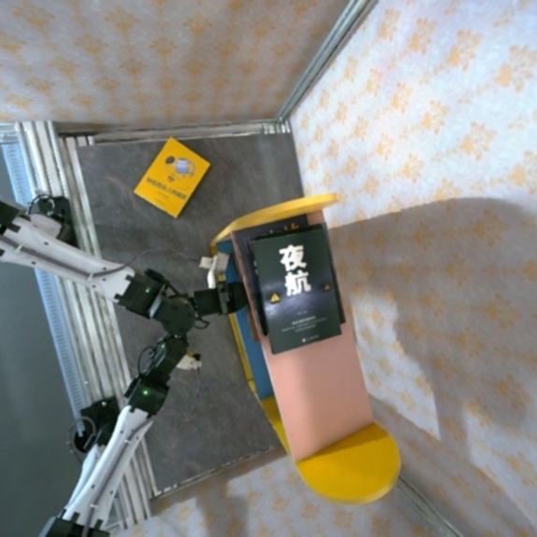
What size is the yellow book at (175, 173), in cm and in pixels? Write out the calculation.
Real size ≈ 21.2 cm
Endpoints: (154, 205), (191, 150)
Size in the image = sqrt((191 - 154)^2 + (205 - 150)^2) = 66 px
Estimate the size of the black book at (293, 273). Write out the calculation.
Real size ≈ 21.0 cm
Endpoints: (286, 234), (308, 344)
Size in the image = sqrt((308 - 286)^2 + (344 - 234)^2) = 112 px
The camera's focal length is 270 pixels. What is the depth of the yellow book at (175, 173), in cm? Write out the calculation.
Depth = focal length * real size / size in the image = 270 * 21.2 / 66 = 86.7 cm
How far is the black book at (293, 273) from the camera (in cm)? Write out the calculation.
Depth = focal length * real size / size in the image = 270 * 21.0 / 112 = 50.6 cm
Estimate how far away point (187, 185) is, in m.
0.857
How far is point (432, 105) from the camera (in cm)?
48.3
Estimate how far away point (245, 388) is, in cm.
93.4
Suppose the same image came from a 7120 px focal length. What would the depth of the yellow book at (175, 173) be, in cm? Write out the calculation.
Depth = focal length * real size / size in the image = 7120 * 21.2 / 66 = 2287.0 cm
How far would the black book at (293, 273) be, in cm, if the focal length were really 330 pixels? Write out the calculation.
Depth = focal length * real size / size in the image = 330 * 21.0 / 112 = 61.9 cm
